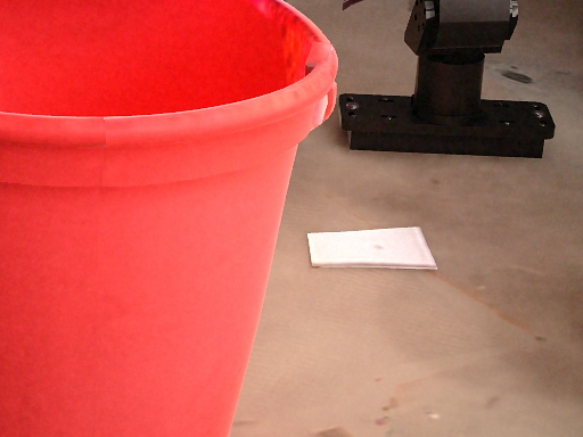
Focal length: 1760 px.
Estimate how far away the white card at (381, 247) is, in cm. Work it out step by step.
Real span ≈ 9.9 cm
Opposite edges: (309, 246), (429, 248)
Apparent span = √((429 − 309)² + (248 − 246)²) = 120 px
Distance = focal length × real span ÷ apparent span = 1760 × 9.9 ÷ 120 = 145.2 cm
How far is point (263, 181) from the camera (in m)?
0.996
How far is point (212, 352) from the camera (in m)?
1.047
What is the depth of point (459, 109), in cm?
161.9
